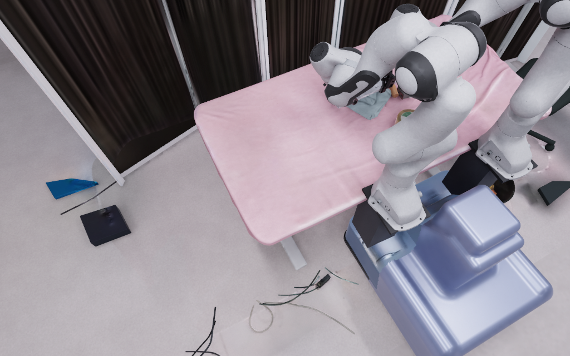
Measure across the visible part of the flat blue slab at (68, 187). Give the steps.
True size ≈ 28.1 cm
Opposite edges: (50, 191), (97, 183)
Size in the image = √((97 - 50)² + (191 - 183)²) = 48 px
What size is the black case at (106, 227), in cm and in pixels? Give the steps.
True size ≈ 19.6 cm
Opposite edges: (99, 209), (111, 240)
Size in the image = √((111 - 99)² + (240 - 209)²) = 33 px
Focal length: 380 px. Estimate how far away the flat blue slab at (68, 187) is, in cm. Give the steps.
Distance = focal length · true size / size in the image = 380 · 28.1 / 48 = 222.5 cm
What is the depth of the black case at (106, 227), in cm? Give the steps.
Distance = focal length · true size / size in the image = 380 · 19.6 / 33 = 225.7 cm
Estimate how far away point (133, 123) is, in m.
2.075
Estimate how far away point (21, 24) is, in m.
1.398
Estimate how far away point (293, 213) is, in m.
1.400
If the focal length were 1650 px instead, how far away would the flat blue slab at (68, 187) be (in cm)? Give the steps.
Distance = focal length · true size / size in the image = 1650 · 28.1 / 48 = 965.9 cm
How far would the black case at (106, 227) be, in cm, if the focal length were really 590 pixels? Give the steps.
Distance = focal length · true size / size in the image = 590 · 19.6 / 33 = 350.4 cm
